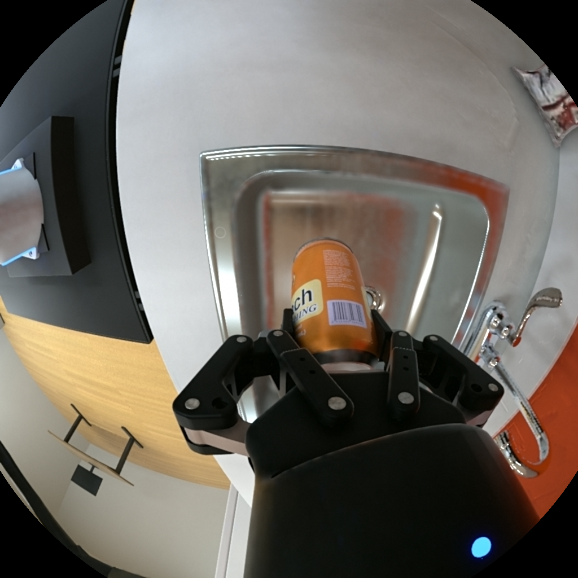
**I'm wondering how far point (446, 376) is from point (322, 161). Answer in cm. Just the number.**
20

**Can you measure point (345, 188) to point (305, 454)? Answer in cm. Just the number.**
31

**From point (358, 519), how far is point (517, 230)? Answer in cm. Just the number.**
37

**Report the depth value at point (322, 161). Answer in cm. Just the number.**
19

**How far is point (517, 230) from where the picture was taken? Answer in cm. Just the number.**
20

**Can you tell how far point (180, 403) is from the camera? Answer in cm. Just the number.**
7

